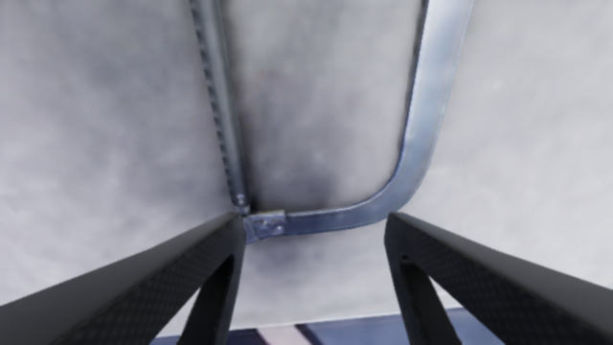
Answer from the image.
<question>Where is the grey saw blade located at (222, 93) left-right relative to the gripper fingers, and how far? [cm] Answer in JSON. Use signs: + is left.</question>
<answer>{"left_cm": 4}</answer>
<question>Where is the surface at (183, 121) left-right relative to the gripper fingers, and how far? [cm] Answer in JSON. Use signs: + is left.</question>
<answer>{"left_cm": 6}</answer>
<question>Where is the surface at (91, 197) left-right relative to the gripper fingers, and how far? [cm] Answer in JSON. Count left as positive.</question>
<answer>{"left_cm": 12}</answer>
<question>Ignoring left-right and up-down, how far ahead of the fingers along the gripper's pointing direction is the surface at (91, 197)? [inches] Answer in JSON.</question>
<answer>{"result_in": 2}</answer>
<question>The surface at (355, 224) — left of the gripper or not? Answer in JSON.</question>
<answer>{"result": false}</answer>
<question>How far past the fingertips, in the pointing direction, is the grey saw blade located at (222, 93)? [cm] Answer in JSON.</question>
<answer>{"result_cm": 3}</answer>
